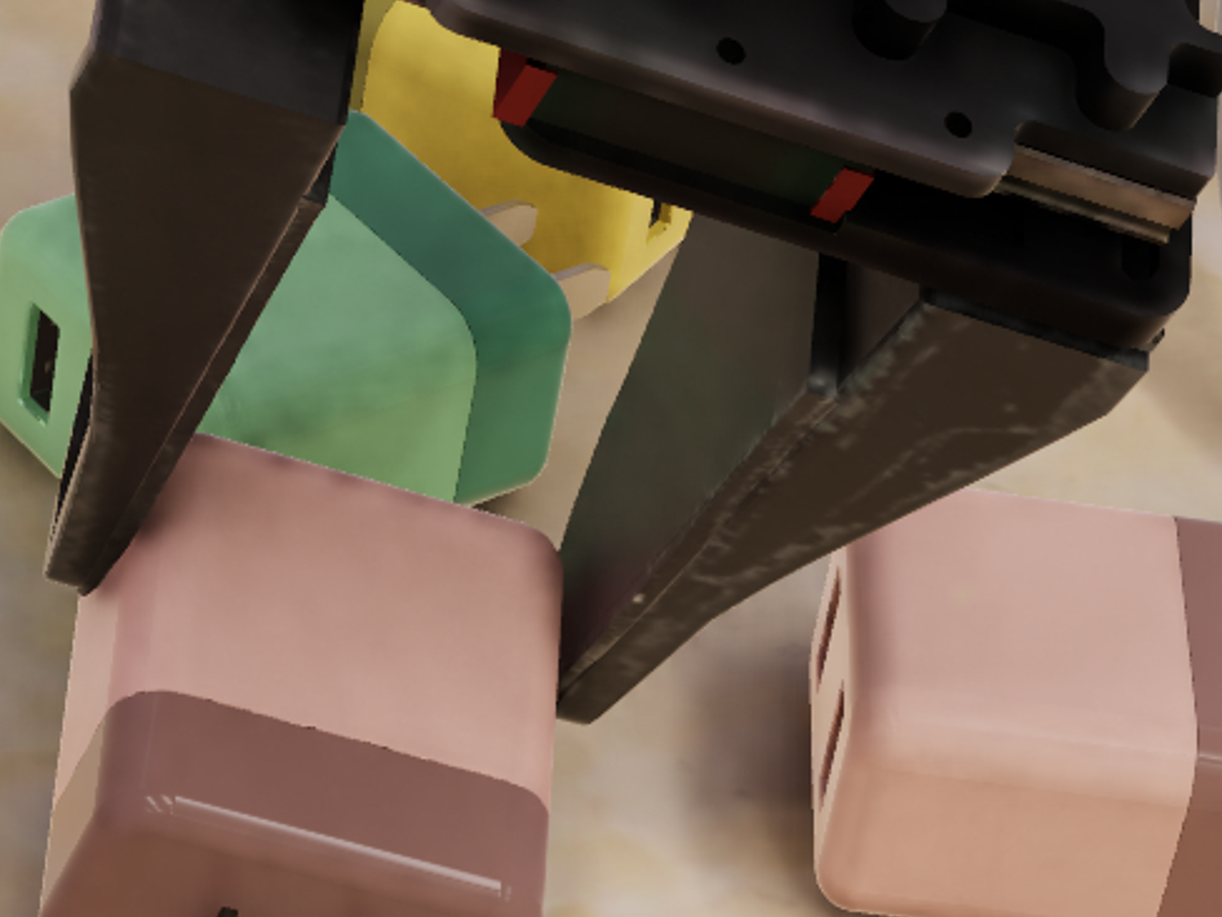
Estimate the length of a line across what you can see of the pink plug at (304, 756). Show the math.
Real size ≈ 4.4 cm
Opposite edges: (62, 726), (550, 787)
Size in pixels = √((550 − 62)² + (787 − 726)²) = 492 px
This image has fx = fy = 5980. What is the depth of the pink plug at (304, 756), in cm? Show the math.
Depth = focal length × real size ÷ size in pixels = 5980 × 4.4 ÷ 492 = 53.5 cm
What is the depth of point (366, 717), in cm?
53.0
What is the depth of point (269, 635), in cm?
53.2
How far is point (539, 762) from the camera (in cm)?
53.5
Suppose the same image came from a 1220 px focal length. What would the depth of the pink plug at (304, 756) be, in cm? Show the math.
Depth = focal length × real size ÷ size in pixels = 1220 × 4.4 ÷ 492 = 10.9 cm
